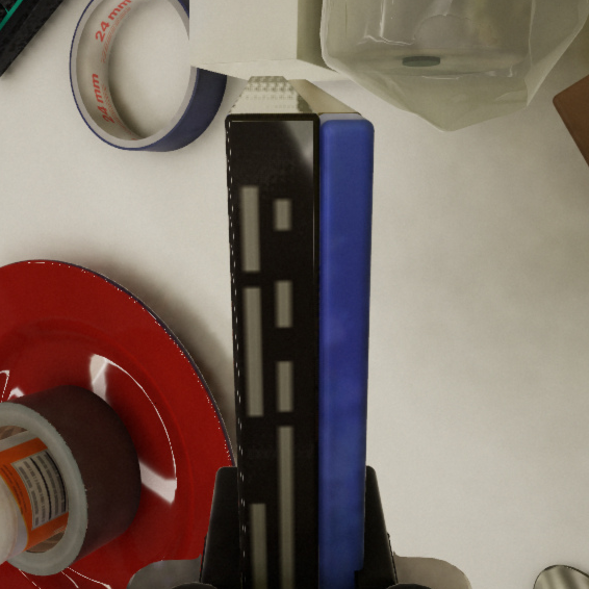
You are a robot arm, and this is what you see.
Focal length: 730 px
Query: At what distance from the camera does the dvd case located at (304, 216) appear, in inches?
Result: 4.0 in
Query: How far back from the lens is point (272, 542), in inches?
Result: 4.7 in
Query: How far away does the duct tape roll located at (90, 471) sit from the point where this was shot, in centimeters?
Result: 40.2 cm
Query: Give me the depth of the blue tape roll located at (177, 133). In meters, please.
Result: 0.372 m
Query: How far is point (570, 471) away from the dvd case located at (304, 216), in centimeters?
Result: 26.6 cm
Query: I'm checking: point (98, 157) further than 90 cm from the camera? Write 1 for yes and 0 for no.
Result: 0
